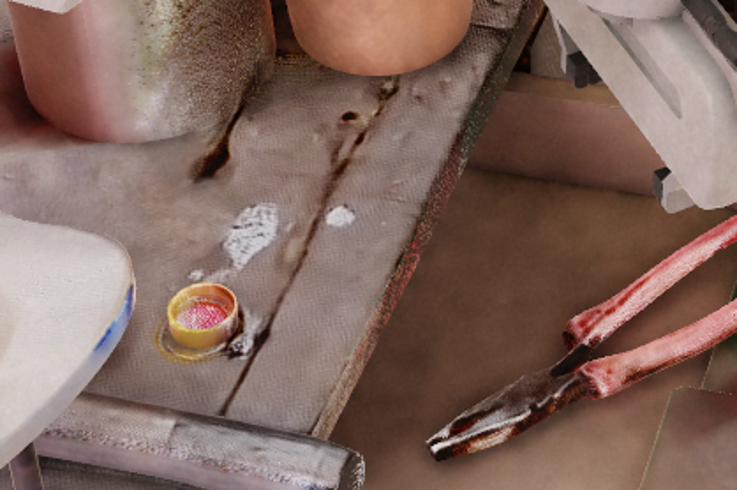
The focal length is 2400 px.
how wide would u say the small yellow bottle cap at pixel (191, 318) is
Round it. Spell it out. three centimetres
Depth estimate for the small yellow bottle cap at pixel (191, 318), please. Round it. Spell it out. one hundred thirteen centimetres
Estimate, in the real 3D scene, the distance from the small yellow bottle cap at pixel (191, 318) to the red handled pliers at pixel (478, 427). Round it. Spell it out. sixteen centimetres
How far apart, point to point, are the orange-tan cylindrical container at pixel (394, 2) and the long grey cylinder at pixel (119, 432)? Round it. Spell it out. twenty-nine centimetres
